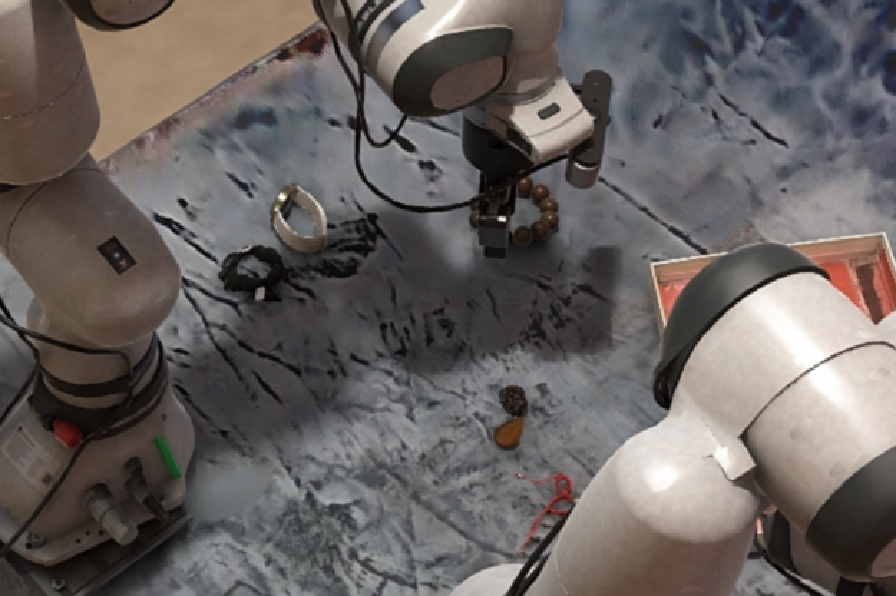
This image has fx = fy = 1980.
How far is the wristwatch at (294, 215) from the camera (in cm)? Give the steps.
Actual size ≈ 7.2 cm
Edges: (276, 197), (325, 246)
Size in the image = √((325 - 276)² + (246 - 197)²) = 69 px
Distance = focal length × actual size / size in the image = 1980 × 7.2 / 69 = 206.6 cm
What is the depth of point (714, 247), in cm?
205.8
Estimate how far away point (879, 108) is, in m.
2.129
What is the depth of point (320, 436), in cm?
198.0
